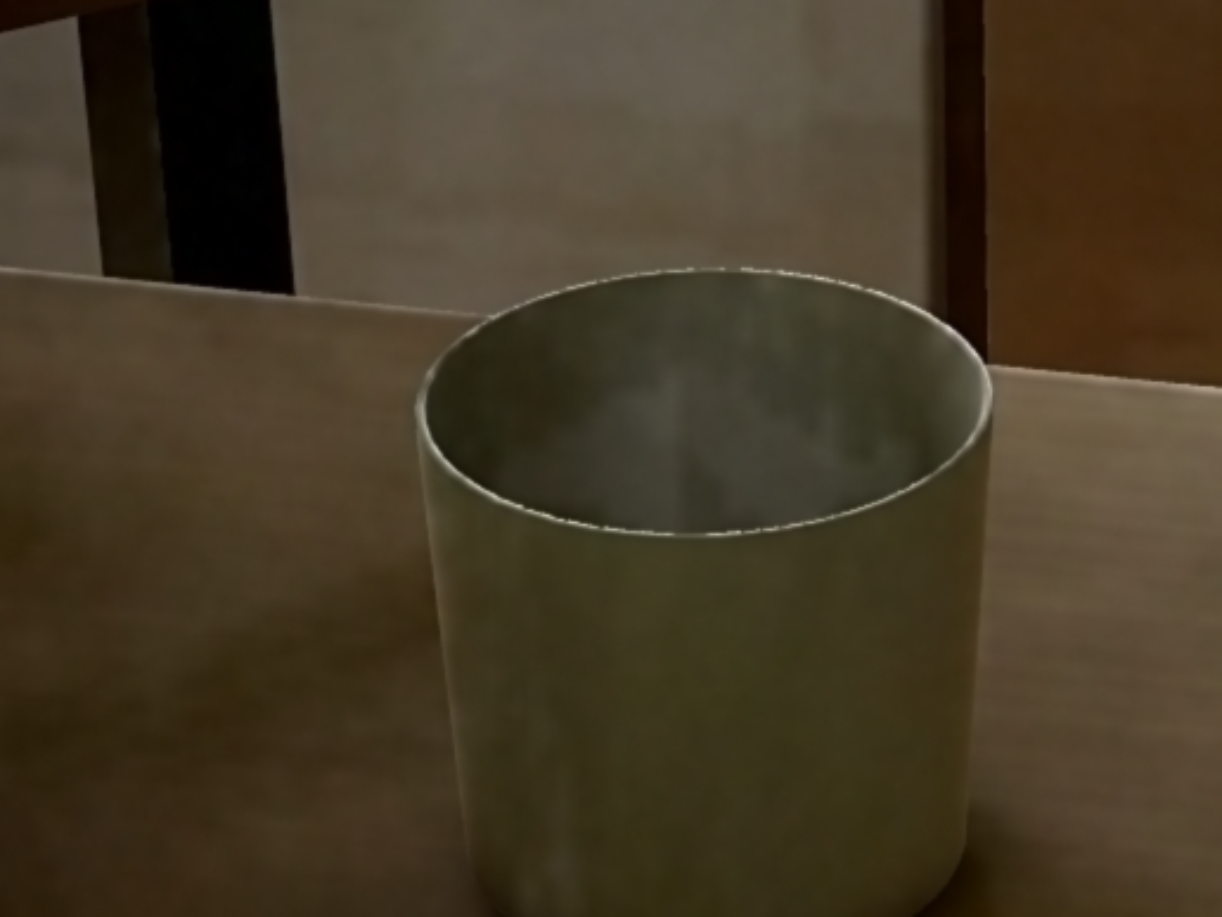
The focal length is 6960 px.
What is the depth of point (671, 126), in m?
3.178
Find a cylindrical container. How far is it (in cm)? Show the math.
Position in the image: (706, 754)
Edges: (438, 619), (979, 619)
Apparent size = 979 - 438 = 541 px
Real size ≈ 11.5 cm
Distance from the camera = focal length * real size / apparent size = 6960 * 11.5 / 541 = 147.9 cm
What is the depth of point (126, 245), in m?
2.468
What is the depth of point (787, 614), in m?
1.446
